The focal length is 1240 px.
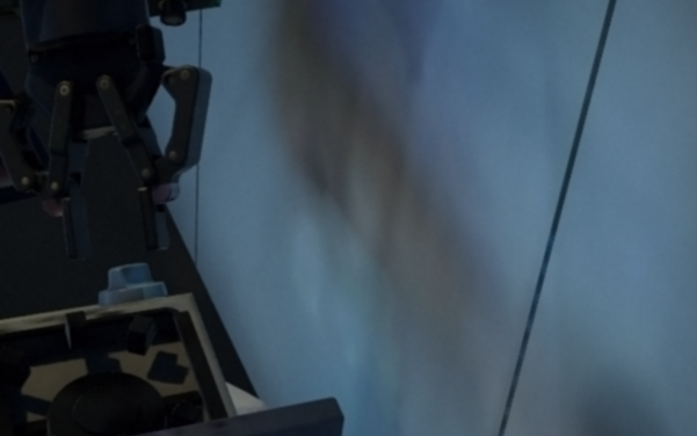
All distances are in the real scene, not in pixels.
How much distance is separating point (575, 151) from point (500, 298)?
28.1 cm

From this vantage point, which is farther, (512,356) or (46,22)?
(512,356)

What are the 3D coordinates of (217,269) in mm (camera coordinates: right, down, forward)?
(-286, 113, 2717)

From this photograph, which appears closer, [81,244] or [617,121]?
[81,244]

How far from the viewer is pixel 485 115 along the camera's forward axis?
145.7 centimetres

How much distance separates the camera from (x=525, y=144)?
1.383m

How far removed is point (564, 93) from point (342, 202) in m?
0.698

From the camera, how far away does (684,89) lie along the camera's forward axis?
1.105 meters

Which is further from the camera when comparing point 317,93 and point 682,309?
point 317,93

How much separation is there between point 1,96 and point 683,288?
81.1 cm

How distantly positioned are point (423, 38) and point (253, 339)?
3.713ft

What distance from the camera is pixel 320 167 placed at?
200.2cm

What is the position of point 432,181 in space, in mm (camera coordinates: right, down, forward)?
(109, -48, 1626)

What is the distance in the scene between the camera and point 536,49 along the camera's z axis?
132.5 centimetres

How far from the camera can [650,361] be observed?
123.6 centimetres

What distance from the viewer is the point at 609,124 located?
1.225 m

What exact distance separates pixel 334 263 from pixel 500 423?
1.754 ft

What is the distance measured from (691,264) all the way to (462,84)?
0.446 meters

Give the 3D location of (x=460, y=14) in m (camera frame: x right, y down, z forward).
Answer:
(0.133, -0.240, 1.467)

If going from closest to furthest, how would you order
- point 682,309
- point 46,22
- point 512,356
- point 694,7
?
point 46,22 → point 694,7 → point 682,309 → point 512,356

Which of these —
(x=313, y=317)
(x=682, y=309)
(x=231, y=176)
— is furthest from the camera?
(x=231, y=176)

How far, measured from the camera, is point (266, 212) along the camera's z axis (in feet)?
7.596

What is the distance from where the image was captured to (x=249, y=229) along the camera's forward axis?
2432 millimetres
